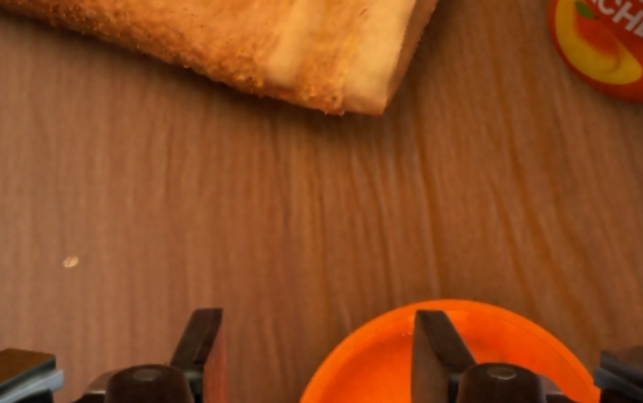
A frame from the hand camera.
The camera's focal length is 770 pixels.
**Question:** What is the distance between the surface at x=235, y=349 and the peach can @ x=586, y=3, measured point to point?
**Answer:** 16.1 cm.

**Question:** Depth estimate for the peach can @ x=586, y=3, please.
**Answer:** 25.9 cm.

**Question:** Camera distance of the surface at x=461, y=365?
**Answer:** 12.4 cm.

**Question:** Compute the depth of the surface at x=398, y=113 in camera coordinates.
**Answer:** 26.9 cm.

